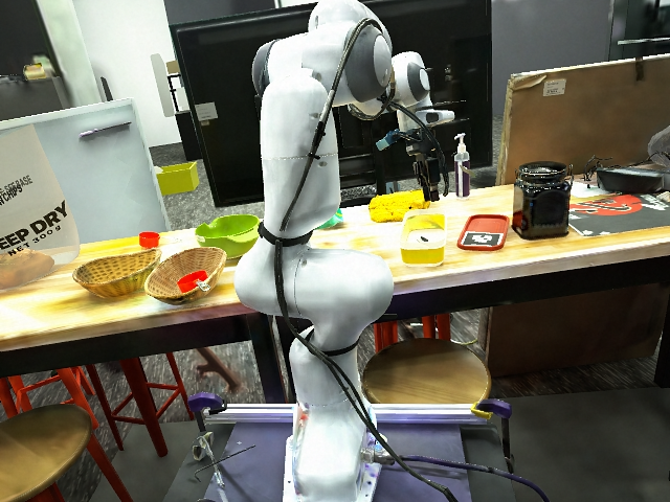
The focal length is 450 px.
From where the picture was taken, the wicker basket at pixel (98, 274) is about 1.23 metres away.
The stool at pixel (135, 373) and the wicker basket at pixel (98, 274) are 0.68 metres apart.
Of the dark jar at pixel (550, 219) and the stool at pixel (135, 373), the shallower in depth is the dark jar.
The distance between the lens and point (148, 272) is 1.16 metres.
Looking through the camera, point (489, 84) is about 2.27 metres away.
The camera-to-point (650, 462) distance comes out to 1.62 metres.
